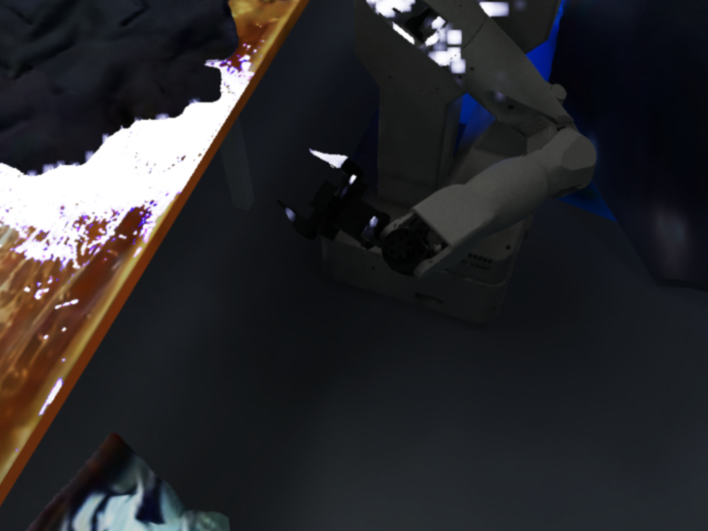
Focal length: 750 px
| distance the dark jacket located at (149, 33) to the point at (373, 36) | 0.45 m |
| more remote of the point at (468, 316) and the point at (500, 96) | the point at (468, 316) |
| which farther the point at (637, 166) vs the point at (91, 19) | the point at (637, 166) |
| the dark jacket located at (149, 33) depth value | 1.38 m |
| the point at (420, 289) rearward offset from the point at (373, 36) | 0.40 m |
| the point at (546, 39) depth (from camera) | 1.41 m |
